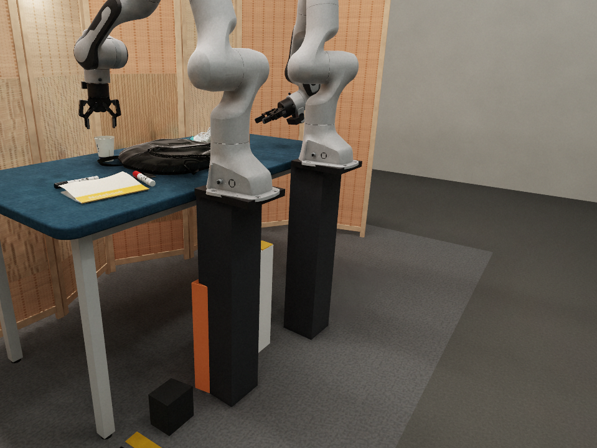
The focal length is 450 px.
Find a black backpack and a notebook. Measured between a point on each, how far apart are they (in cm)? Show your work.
Black backpack: at (191, 152), depth ≈ 160.6 cm
Notebook: at (91, 192), depth ≈ 127.4 cm
Difference across the image ≈ 30.1 cm
Depth difference = 160.6 - 127.4 = 33.2 cm
Total distance = sqrt(difference across the image^2 + depth difference^2) = sqrt(30.1^2 + 33.2^2) = 44.8 cm
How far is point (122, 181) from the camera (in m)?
1.367
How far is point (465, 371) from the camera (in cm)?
167.2
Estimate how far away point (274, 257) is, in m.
2.621
